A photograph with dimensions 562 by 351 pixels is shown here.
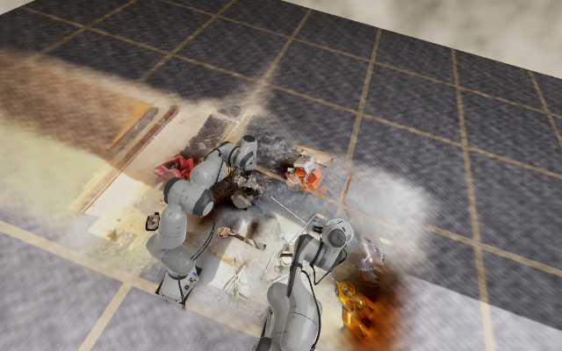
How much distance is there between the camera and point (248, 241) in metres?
1.663

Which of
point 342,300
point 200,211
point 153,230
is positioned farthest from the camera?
point 153,230

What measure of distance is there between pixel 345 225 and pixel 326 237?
17.3cm

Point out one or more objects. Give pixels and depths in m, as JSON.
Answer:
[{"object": "brown strap", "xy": [260, 246], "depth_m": 1.655}, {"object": "engine", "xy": [244, 196], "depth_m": 1.697}, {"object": "brown round cup", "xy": [287, 263], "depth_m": 1.592}]

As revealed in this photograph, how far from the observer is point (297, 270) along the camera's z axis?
0.964m

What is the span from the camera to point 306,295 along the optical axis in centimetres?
89.9

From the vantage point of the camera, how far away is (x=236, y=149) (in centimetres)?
138.6

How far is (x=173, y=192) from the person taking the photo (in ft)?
3.519

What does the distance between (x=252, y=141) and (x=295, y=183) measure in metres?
0.577

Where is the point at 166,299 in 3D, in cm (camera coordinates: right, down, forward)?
(-61.0, 66.2, 141.3)

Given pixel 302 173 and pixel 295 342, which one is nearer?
pixel 295 342

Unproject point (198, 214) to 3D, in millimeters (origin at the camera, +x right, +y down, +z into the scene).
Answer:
(-334, 157, 1066)

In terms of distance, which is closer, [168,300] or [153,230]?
[168,300]

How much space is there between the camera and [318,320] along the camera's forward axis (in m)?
0.863

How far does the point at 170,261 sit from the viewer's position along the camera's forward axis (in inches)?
46.21

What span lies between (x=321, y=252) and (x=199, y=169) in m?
0.590

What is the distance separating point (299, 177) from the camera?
183.5 cm

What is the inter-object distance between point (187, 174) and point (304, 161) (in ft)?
2.638
